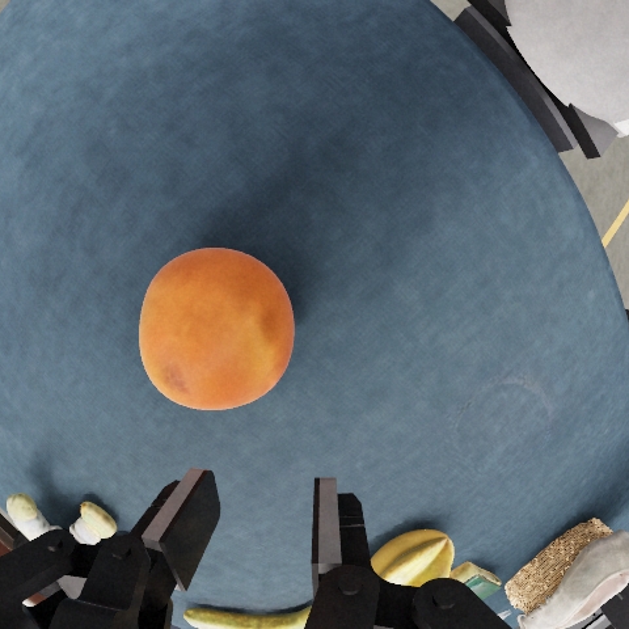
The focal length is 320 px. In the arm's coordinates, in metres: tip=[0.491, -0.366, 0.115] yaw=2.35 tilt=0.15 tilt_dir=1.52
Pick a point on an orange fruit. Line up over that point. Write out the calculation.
Orange fruit: pixel (203, 309)
Where the gripper would land: (276, 370)
Gap right in the picture ≈ -0.020 m
Gap up in the picture ≈ 0.055 m
Picture right, in the arm's axes = (cos(yaw), sin(yaw)) = (cos(2.35), sin(2.35)) = (-0.703, 0.711)
Picture up, in the arm's axes = (-sin(yaw), cos(yaw)) = (-0.711, -0.703)
Move = gap right · picture right + gap up · picture up = -0.020 · (-0.703, 0.711) + 0.055 · (-0.711, -0.703) = (-0.025, -0.053) m
Goal = tip + move = (0.491, -0.366) + (-0.025, -0.053) = (0.466, -0.419) m
Length of the move = √((-0.025)² + (-0.053)²) = 0.059 m
Already lined up (within 0.02 m)? 0.059 ≥ 0.02, so no
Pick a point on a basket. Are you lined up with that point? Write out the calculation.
Basket: pixel (585, 573)
Where the gripper would land: (276, 370)
Gap right in the picture ≈ 0.345 m
Gap up in the picture ≈ -0.287 m
Picture right, in the arm's axes = (cos(yaw), sin(yaw)) = (cos(2.35), sin(2.35)) = (-0.703, 0.711)
Picture up, in the arm's axes = (-sin(yaw), cos(yaw)) = (-0.711, -0.703)
Move = gap right · picture right + gap up · picture up = 0.345 · (-0.703, 0.711) + (-0.287) · (-0.711, -0.703) = (-0.038, 0.447) m
Goal = tip + move = (0.491, -0.366) + (-0.038, 0.447) = (0.453, 0.081) m
Length of the move = √((-0.038)² + 0.447²) = 0.449 m
Lined up (within 0.02 m)? 0.449 ≥ 0.02, so no
